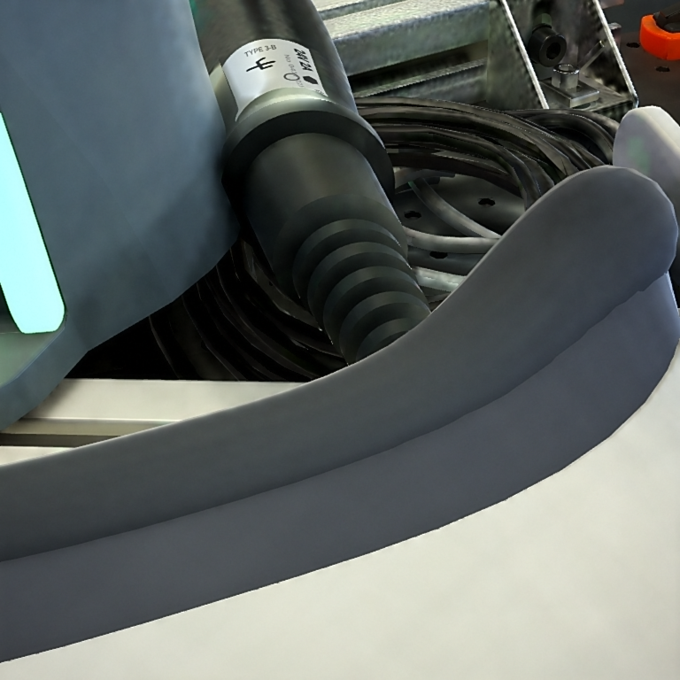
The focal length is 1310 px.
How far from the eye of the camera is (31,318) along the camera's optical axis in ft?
0.907

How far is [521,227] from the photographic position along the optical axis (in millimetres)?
159

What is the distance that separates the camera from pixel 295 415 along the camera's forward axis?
131 mm

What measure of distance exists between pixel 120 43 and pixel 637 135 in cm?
12.4

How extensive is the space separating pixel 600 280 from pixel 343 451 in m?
0.041

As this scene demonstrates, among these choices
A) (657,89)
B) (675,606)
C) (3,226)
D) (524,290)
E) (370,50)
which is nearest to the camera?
(675,606)

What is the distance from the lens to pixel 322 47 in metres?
0.362

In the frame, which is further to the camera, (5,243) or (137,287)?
(137,287)

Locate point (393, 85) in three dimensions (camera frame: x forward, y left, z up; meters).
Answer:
(0.468, -0.019, 0.091)

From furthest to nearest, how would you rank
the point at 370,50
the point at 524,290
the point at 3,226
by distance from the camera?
the point at 370,50 → the point at 3,226 → the point at 524,290

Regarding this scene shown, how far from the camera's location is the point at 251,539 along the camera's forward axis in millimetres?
121

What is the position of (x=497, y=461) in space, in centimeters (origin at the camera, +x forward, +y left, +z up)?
(13.0, -1.6, -1.2)

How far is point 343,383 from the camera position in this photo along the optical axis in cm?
13.5

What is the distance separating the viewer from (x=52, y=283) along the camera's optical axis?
27.6 centimetres

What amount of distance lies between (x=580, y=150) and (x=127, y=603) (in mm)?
314

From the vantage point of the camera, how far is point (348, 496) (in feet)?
0.412

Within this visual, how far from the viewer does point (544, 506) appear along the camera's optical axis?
125mm

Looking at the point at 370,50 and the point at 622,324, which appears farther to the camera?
the point at 370,50

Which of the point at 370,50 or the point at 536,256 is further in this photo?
the point at 370,50

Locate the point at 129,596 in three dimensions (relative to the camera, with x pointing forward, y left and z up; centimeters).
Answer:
(11.6, 1.9, -2.3)

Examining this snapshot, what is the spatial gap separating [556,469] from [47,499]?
49 millimetres

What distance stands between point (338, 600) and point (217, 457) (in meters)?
0.020

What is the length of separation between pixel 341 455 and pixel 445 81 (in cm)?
36.5
